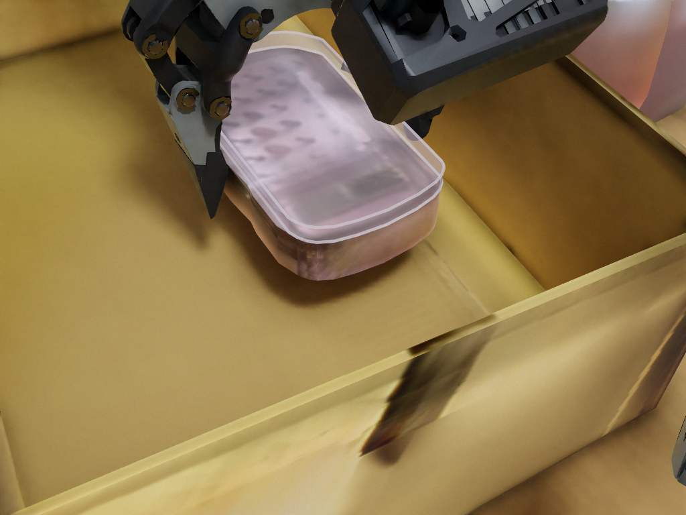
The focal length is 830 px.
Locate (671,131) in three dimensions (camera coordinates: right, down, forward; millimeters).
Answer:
(169, -65, 428)

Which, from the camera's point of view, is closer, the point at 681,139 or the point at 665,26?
the point at 665,26

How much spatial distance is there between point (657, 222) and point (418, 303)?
0.107 metres

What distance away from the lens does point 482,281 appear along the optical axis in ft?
1.172

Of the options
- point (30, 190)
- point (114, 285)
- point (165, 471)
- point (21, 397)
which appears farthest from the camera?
point (30, 190)

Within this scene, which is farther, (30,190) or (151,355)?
(30,190)

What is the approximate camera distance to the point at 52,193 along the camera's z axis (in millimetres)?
388

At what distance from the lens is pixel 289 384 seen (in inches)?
12.67

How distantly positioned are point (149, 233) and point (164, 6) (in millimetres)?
126

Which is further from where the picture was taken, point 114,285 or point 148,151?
point 148,151

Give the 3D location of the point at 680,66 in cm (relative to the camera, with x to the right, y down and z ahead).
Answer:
(15.9, -9.0, 39.2)

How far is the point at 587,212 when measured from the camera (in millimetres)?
310

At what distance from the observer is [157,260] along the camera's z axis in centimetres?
36.2

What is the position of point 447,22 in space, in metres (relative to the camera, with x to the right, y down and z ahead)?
(0.026, -0.058, 0.206)

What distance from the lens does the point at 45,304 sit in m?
0.346

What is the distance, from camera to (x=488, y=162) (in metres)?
0.359

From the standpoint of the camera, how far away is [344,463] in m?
0.217

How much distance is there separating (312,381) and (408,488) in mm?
86

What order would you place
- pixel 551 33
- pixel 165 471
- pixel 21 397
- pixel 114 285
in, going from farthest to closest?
pixel 114 285
pixel 21 397
pixel 551 33
pixel 165 471

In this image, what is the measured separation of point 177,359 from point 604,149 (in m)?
0.179

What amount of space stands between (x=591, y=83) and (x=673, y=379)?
12.5cm

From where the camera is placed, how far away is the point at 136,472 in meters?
0.177

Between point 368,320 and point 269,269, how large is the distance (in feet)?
0.164
